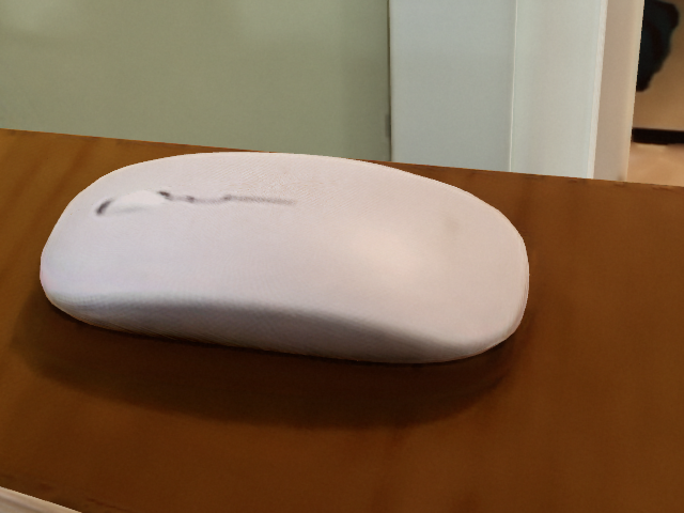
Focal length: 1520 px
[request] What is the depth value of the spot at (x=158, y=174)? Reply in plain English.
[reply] The spot at (x=158, y=174) is at a depth of 35.8 centimeters.
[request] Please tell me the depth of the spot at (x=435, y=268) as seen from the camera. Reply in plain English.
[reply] The range from the camera to the spot at (x=435, y=268) is 33.3 centimeters.
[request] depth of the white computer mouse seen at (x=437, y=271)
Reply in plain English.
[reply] The distance between the lens and the white computer mouse seen at (x=437, y=271) is 33.3 centimeters.
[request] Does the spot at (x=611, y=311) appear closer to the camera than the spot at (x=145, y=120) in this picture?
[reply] Yes
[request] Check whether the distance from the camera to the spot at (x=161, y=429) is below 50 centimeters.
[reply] Yes
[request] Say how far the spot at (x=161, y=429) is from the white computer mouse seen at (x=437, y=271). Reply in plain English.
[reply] The distance from the spot at (x=161, y=429) to the white computer mouse seen at (x=437, y=271) is 6.9 centimeters.
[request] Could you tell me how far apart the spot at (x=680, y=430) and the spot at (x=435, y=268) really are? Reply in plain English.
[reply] The segment joining the spot at (x=680, y=430) and the spot at (x=435, y=268) has a length of 6.3 centimeters.
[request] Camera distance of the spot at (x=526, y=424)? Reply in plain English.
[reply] From the look of it, the spot at (x=526, y=424) is 32.6 centimeters from the camera.
